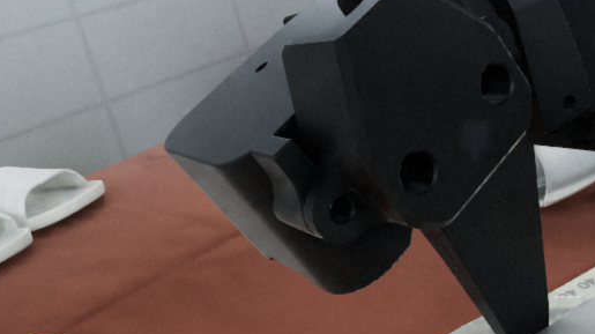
The distance from the camera to the surface at (186,228) is 0.624 metres.
The surface at (456,102) lies at a distance from the surface at (485,235) of about 0.121 metres.
The surface at (374,210) and the surface at (485,235) differ in depth, and the closer of them is the surface at (374,210).
Measured in 3D, the distance from the surface at (62,231) to the surface at (374,210) is 0.661 metres.
The estimated depth of the surface at (523,301) from the camera is 0.212 metres.
Along the camera's viewing axis, the surface at (515,283) is 0.211 metres out.
The real-world distance between the surface at (515,283) and the surface at (186,228) is approximately 0.444 metres.
